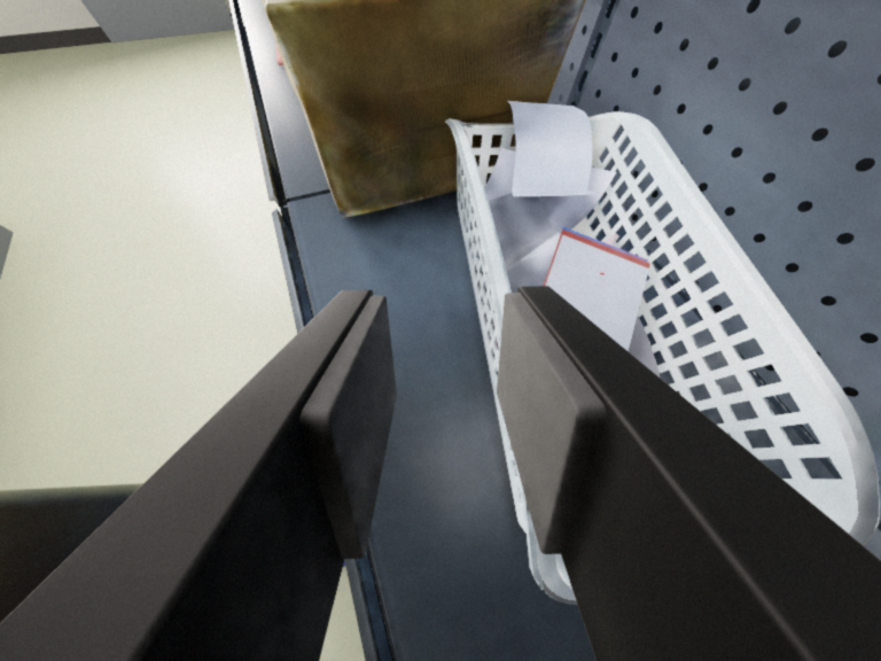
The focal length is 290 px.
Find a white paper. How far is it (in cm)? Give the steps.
Location: (540, 127)
Endpoints: (553, 104), (557, 196)
Size in pixels = sqrt((557 - 553)^2 + (196 - 104)^2) = 92 px
Actual size: about 6.7 cm
Depth = focal length * actual size / size in pixels = 290 * 6.7 / 92 = 21.1 cm
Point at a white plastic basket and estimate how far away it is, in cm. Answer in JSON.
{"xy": [734, 279], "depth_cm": 13.4}
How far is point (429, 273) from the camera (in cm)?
22.9
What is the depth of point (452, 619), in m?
0.14
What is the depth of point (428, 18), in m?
0.15
